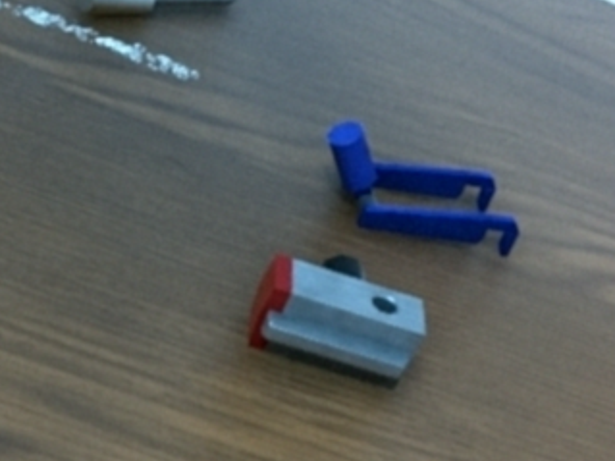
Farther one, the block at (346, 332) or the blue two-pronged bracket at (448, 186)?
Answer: blue two-pronged bracket
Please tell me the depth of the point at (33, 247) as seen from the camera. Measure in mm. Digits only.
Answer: 369
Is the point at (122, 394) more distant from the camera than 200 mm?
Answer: yes
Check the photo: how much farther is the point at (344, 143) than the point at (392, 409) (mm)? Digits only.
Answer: 67
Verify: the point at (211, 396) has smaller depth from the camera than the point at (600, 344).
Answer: yes
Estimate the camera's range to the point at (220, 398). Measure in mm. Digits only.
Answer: 346
